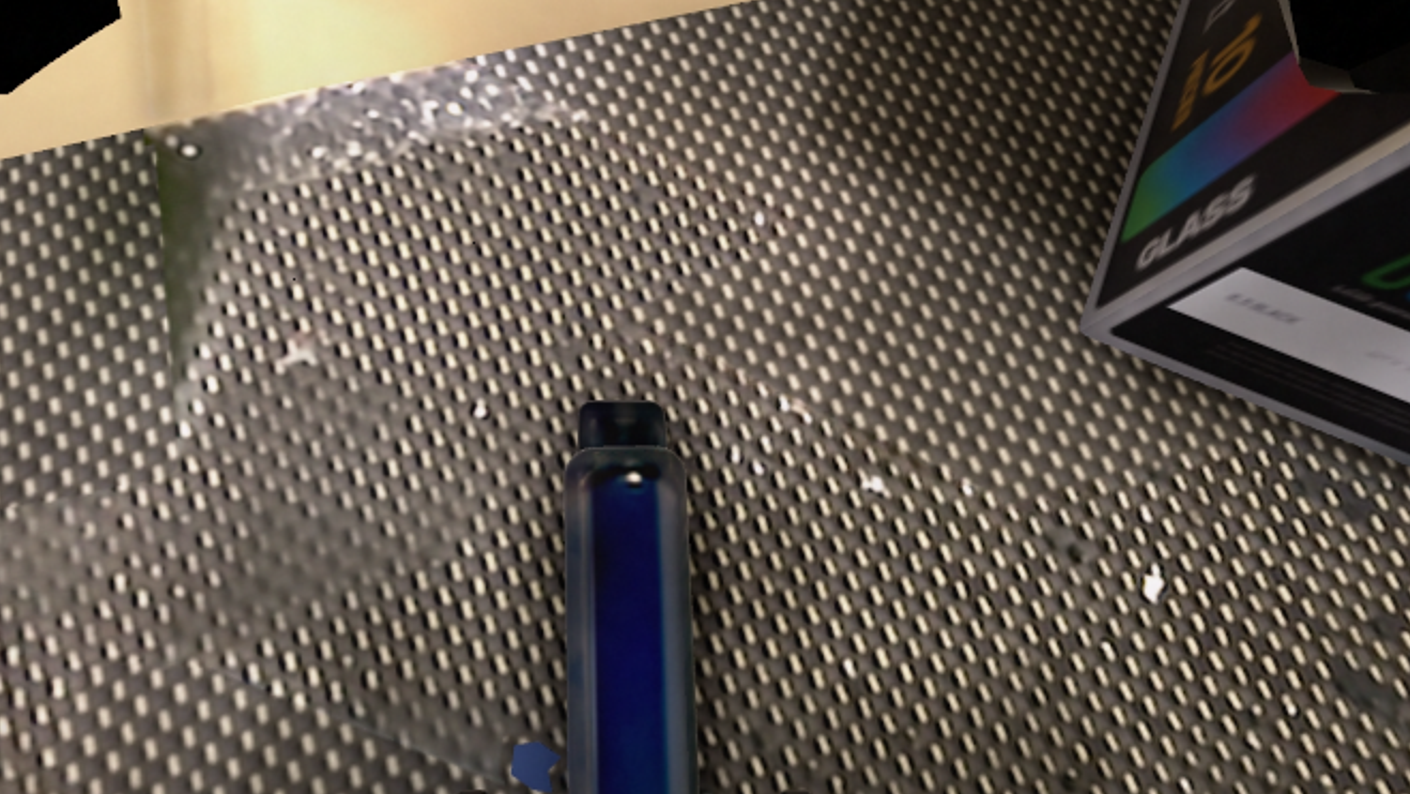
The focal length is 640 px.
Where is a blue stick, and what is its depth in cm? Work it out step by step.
Pixel: (638, 700)
Opposite edges: (567, 663), (693, 660)
Size in pixels = sqrt((693 - 567)^2 + (663 - 660)^2) = 126 px
True size ≈ 2.8 cm
Depth = focal length * true size / size in pixels = 640 * 2.8 / 126 = 14.2 cm
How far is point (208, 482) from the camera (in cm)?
15.7
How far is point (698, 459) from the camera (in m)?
0.164
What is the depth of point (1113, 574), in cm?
16.2
